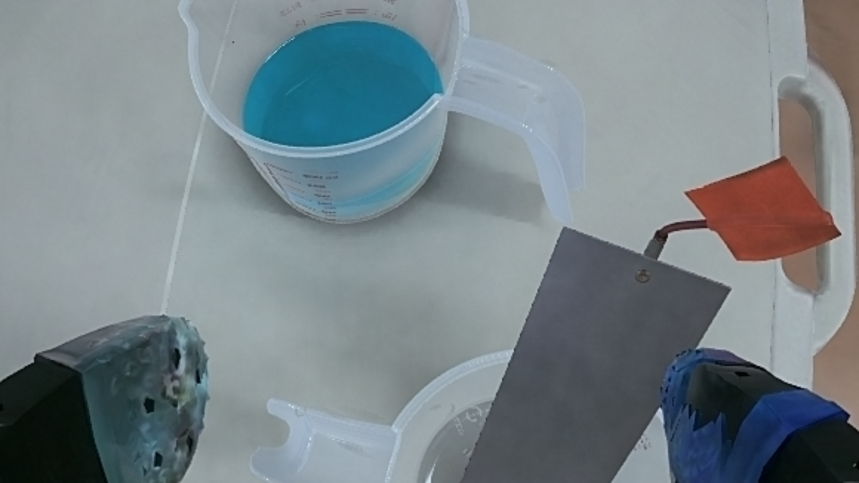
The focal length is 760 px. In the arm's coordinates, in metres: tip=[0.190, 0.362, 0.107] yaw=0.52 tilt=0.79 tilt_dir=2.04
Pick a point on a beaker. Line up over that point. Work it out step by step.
Beaker: at (329, 100)
Where the gripper would land: (438, 384)
Offset right in the image ≈ -0.049 m
Offset up in the image ≈ 0.108 m
Image right, in the arm's axes = (cos(yaw), sin(yaw)) = (cos(0.52), sin(0.52)) = (0.868, 0.497)
Image up, in the arm's axes = (-sin(yaw), cos(yaw)) = (-0.497, 0.868)
Move = offset right × image right + offset up × image up = -0.049 × (0.868, 0.497) + 0.108 × (-0.497, 0.868) = (-0.096, 0.069) m
Target = tip + move = (0.190, 0.362) + (-0.096, 0.069) = (0.094, 0.431) m
Distance to move = √((-0.096)² + 0.069²) = 0.118 m
Lined up already (within 0.02 m)? 0.118 ≥ 0.02, so no
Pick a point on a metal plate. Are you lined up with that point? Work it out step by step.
Metal plate: at (559, 431)
Where the gripper would land: (438, 384)
Offset right in the image ≈ 0.036 m
Offset up in the image ≈ -0.011 m
Image right, in the arm's axes = (cos(yaw), sin(yaw)) = (cos(0.52), sin(0.52)) = (0.868, 0.497)
Image up, in the arm's axes = (-sin(yaw), cos(yaw)) = (-0.497, 0.868)
Move = offset right × image right + offset up × image up = 0.036 × (0.868, 0.497) + (-0.011) × (-0.497, 0.868) = (0.037, 0.008) m
Target = tip + move = (0.190, 0.362) + (0.037, 0.008) = (0.227, 0.370) m
Distance to move = √(0.037² + 0.008²) = 0.038 m
Lined up (within 0.02 m)? 0.038 ≥ 0.02, so no
